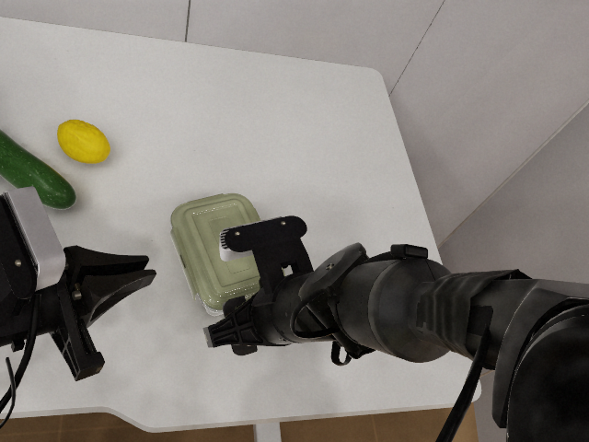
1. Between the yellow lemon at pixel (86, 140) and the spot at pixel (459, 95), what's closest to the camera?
The yellow lemon at pixel (86, 140)
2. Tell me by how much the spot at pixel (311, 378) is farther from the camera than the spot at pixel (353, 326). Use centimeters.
27.5 cm
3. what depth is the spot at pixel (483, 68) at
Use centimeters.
95.6 cm
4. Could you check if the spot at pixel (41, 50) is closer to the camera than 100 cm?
Yes
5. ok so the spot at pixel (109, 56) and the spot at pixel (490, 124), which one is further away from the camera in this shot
The spot at pixel (490, 124)
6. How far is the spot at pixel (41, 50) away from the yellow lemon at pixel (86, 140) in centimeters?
22.2 cm
